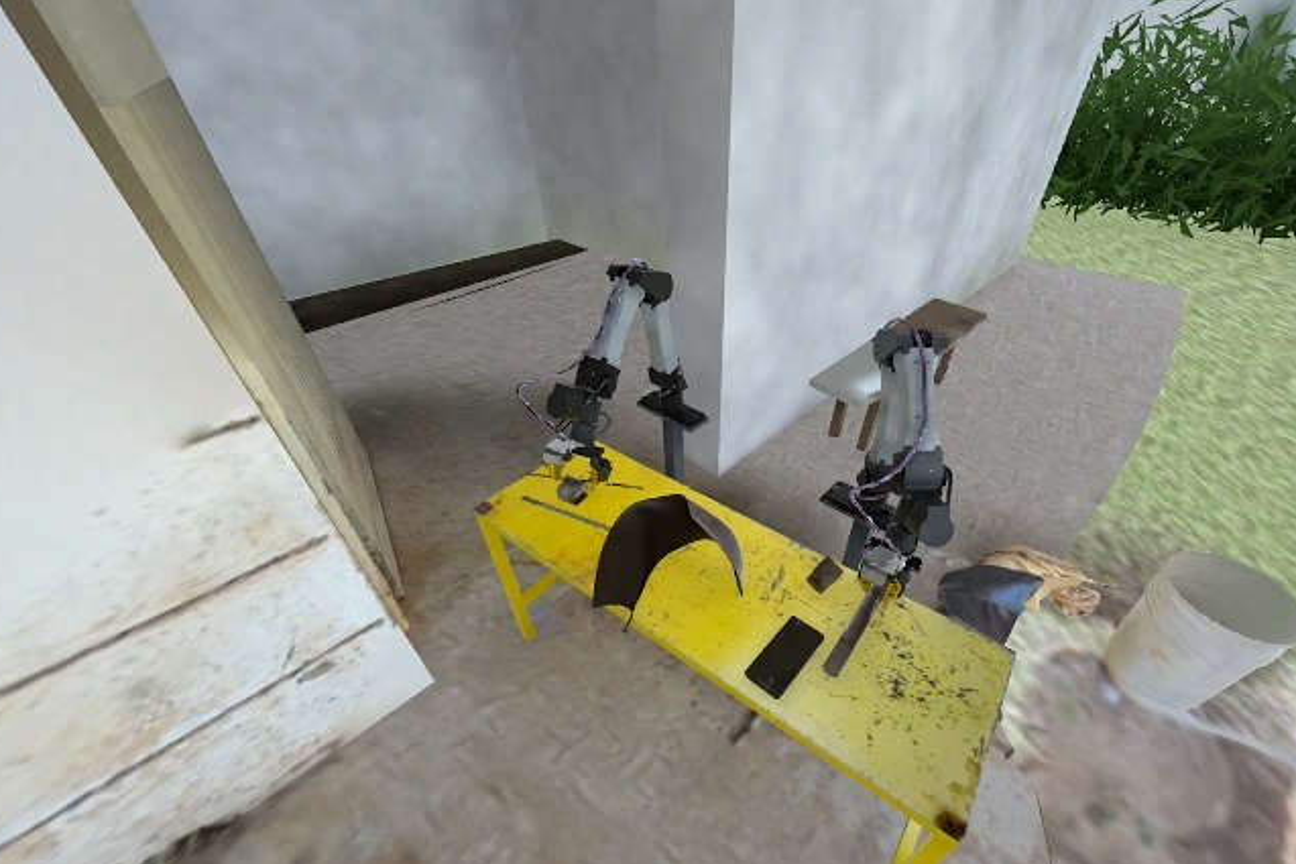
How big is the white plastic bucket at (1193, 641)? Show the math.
Real size: about 48.7 cm
Edge pixels: (1161, 703), (1257, 569)
Size in pixels = sqrt((1257 - 1161)^2 + (703 - 569)^2) = 165 px
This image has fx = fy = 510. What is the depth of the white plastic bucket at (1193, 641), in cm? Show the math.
Depth = focal length * real size / size in pixels = 510 * 48.7 / 165 = 150.5 cm
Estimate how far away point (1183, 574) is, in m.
1.62
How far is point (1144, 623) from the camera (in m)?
1.56
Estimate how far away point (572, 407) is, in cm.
105.9
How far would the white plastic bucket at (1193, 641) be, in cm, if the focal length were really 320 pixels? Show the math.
Depth = focal length * real size / size in pixels = 320 * 48.7 / 165 = 94.4 cm
